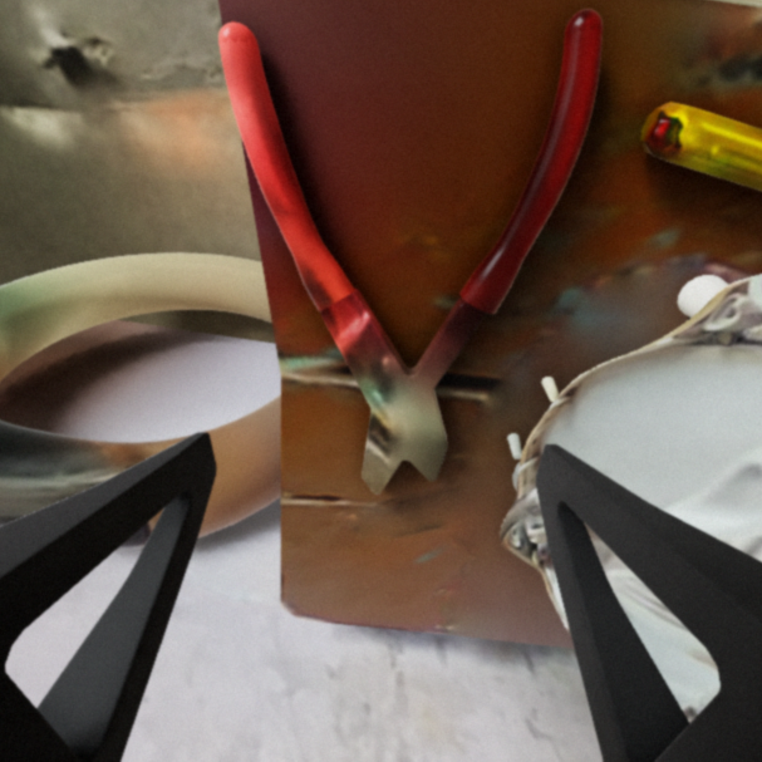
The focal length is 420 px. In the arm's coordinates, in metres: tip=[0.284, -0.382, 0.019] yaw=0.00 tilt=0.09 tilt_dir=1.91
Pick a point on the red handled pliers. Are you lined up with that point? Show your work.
Red handled pliers: pixel (411, 403)
Going straight down, the gripper lands at: (389, 324)
Error right in the image ~ 0.013 m
Error up in the image ~ -0.037 m
Image right, in the arm's axes = (cos(yaw), sin(yaw)) = (cos(0.00), sin(0.00)) = (1.000, 0.000)
Image up, in the arm's axes = (-sin(yaw), cos(yaw)) = (0.000, 1.000)
Move = error right * image right + error up * image up = 0.013 * (1.000, 0.000) + (-0.037) * (0.000, 1.000) = (0.013, -0.037) m
Goal = tip + move = (0.284, -0.382) + (0.013, -0.037) = (0.297, -0.419) m
Length of the move = sqrt(0.013**2 + (-0.037)**2) = 0.039 m
Lined up (within 0.02 m)? 0.039 >= 0.02, so no
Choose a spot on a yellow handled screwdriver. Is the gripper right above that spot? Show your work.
Yellow handled screwdriver: pixel (741, 158)
Going straight down, the gripper lands at: (389, 324)
Error right in the image ~ 0.128 m
Error up in the image ~ 0.077 m
Image right, in the arm's axes = (cos(yaw), sin(yaw)) = (cos(0.00), sin(0.00)) = (1.000, 0.000)
Image up, in the arm's axes = (-sin(yaw), cos(yaw)) = (0.000, 1.000)
Move = error right * image right + error up * image up = 0.128 * (1.000, 0.000) + 0.077 * (0.000, 1.000) = (0.128, 0.077) m
Goal = tip + move = (0.284, -0.382) + (0.128, 0.077) = (0.412, -0.305) m
Length of the move = sqrt(0.128**2 + 0.077**2) = 0.149 m
Lined up (within 0.02 m)? 0.149 >= 0.02, so no
